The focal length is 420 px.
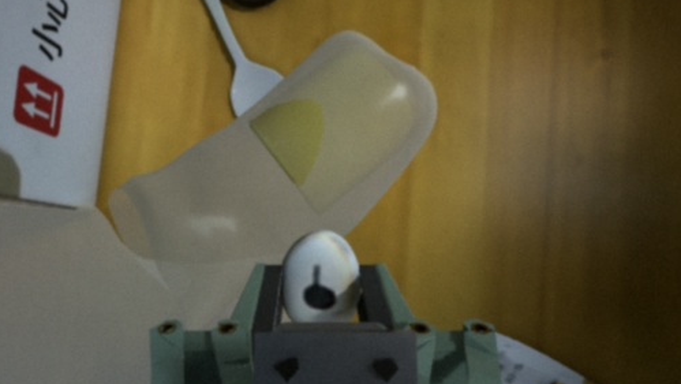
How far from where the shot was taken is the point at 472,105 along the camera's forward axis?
0.321 metres

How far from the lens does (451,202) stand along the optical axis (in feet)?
1.023

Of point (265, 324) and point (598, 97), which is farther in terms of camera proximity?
point (598, 97)

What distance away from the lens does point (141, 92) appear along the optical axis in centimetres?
31.8

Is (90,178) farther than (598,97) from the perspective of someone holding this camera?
No

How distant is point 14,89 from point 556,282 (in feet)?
1.181

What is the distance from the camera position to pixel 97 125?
30.0 centimetres

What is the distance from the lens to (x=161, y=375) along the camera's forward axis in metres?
0.111

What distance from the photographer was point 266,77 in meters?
0.316

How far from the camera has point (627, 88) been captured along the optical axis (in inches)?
12.74

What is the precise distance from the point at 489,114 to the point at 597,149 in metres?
0.080

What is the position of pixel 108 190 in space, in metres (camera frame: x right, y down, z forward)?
(-0.177, -0.001, 0.309)

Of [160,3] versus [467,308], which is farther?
[160,3]

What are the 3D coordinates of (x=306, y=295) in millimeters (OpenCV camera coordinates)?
(-16, 46, 185)

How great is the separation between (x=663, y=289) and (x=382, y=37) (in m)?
0.267

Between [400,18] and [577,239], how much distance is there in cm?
20.6

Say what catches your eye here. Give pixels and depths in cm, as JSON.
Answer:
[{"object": "translucent container", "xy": [234, 178], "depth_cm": 23.9}, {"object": "white spoon", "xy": [251, 82], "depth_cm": 31.6}]

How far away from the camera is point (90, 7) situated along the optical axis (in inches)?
11.21
